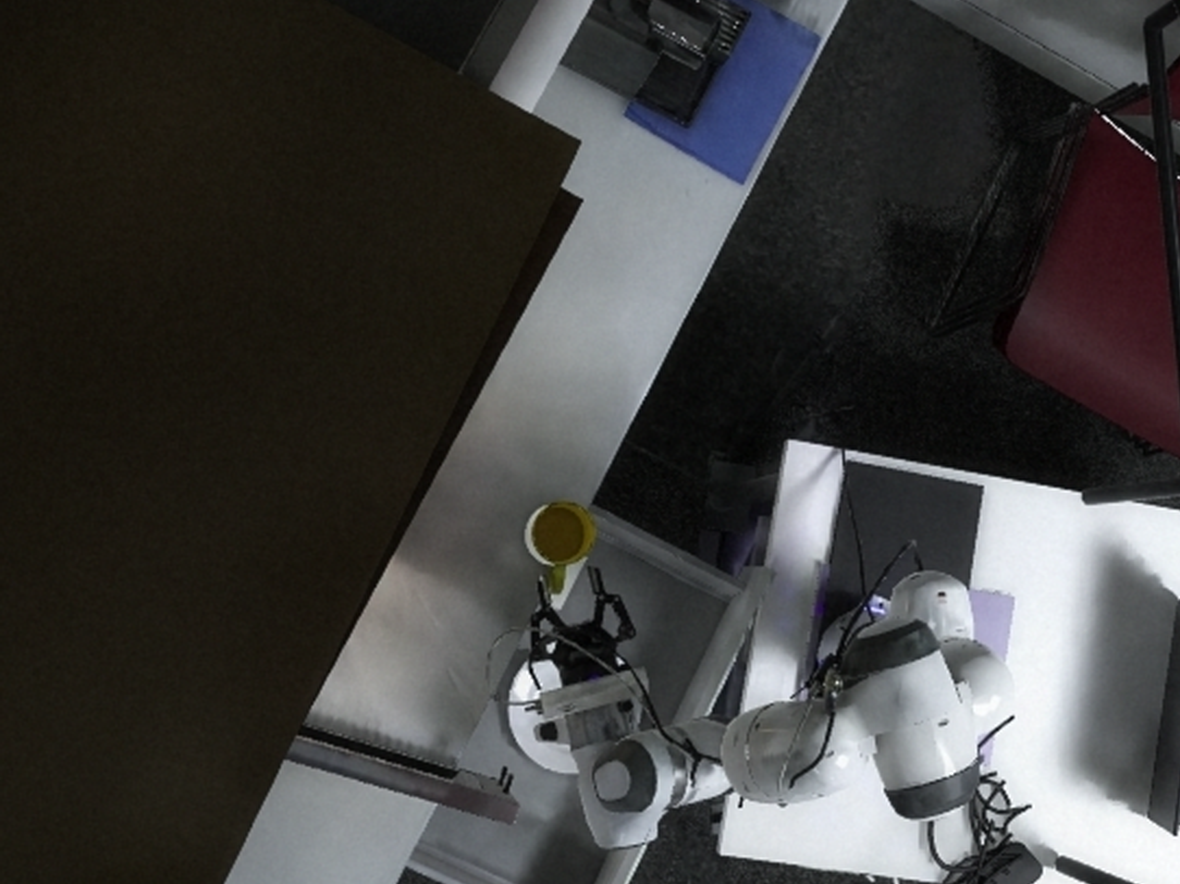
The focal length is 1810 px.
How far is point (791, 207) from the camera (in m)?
3.488
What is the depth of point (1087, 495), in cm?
271.3
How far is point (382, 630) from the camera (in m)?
2.327
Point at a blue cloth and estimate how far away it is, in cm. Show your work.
Pixel: (713, 133)
Endpoints: (681, 152), (764, 5)
Apparent size = √((764 - 681)² + (152 - 5)²) = 169 px
Real size ≈ 24.7 cm
Depth = focal length · real size / apparent size = 1810 · 24.7 / 169 = 264.5 cm
